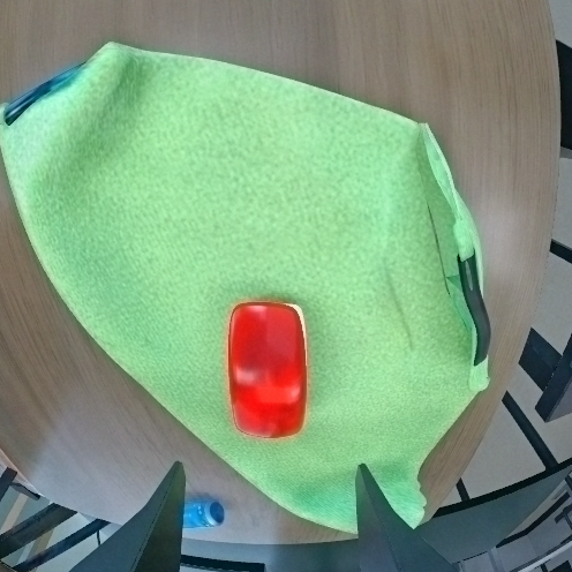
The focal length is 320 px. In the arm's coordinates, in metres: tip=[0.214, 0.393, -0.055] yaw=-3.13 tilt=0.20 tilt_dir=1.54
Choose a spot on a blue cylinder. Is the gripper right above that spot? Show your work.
Blue cylinder: at (210, 509)
Going straight down, the gripper lands at: (271, 416)
Gap right in the picture ≈ -0.044 m
Gap up in the picture ≈ -0.100 m
Picture right, in the arm's axes = (cos(yaw), sin(yaw)) = (cos(-3.13), sin(-3.13)) = (-1.000, -0.012)
Picture up, in the arm's axes = (-sin(yaw), cos(yaw)) = (0.012, -1.000)
Move = gap right × picture right + gap up × picture up = -0.044 × (-1.000, -0.012) + (-0.100) × (0.012, -1.000) = (0.043, 0.101) m
Target = tip + move = (0.214, 0.393) + (0.043, 0.101) = (0.257, 0.494) m
Distance to move = √(0.043² + 0.101²) = 0.110 m
Lined up (within 0.02 m)? 0.110 ≥ 0.02, so no
